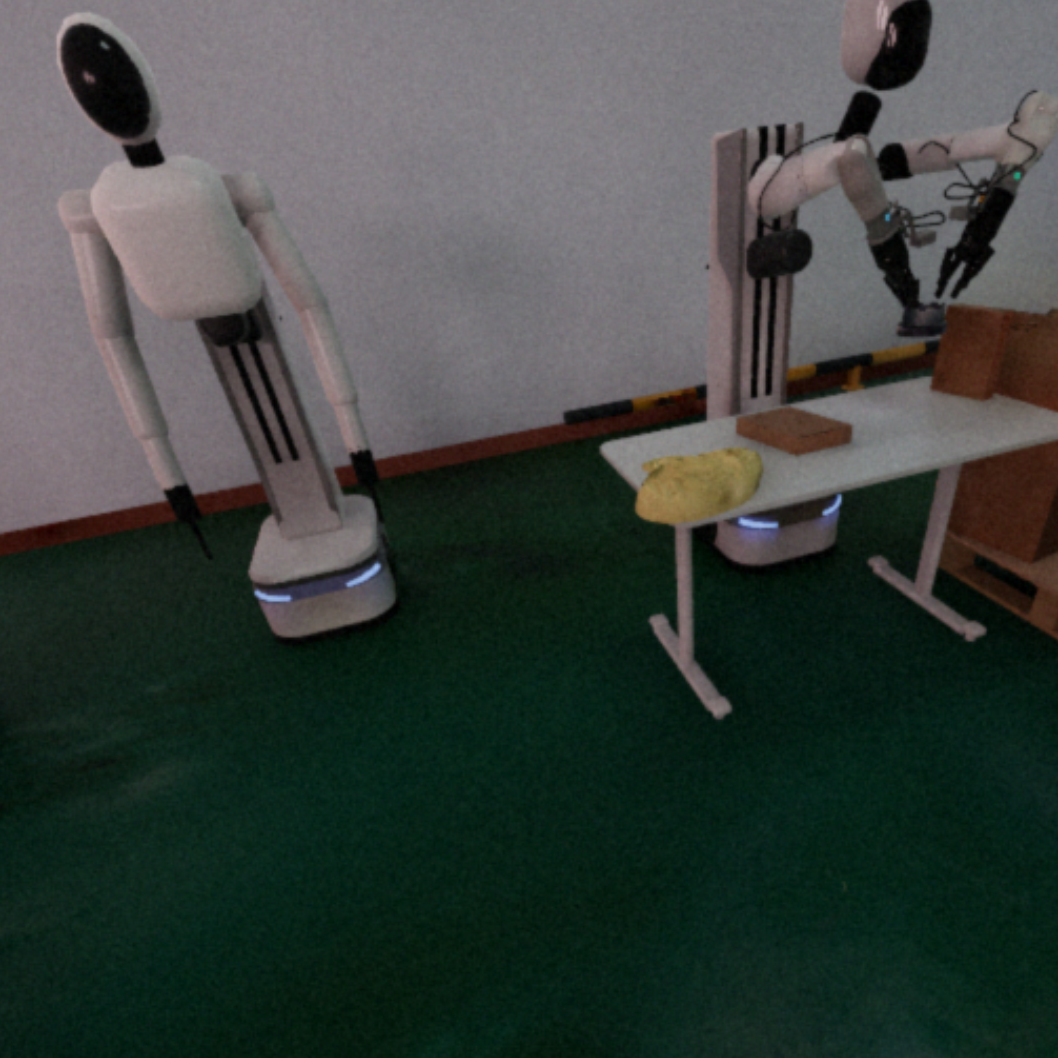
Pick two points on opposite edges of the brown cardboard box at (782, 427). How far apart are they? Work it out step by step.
Physical span ≈ 28.2 cm
Endpoints: (744, 416), (841, 445)
Span in pixels = √((841 − 744)² + (445 − 416)²) = 101 px
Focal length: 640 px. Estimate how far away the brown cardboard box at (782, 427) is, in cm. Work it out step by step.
Depth = focal length × physical span ÷ span in pixels = 640 × 28.2 ÷ 101 = 178.7 cm
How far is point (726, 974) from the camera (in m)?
1.31
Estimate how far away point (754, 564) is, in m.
2.48
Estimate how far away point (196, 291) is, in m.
1.74
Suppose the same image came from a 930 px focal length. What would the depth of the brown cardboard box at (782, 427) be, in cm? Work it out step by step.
Depth = focal length × physical span ÷ span in pixels = 930 × 28.2 ÷ 101 = 259.7 cm
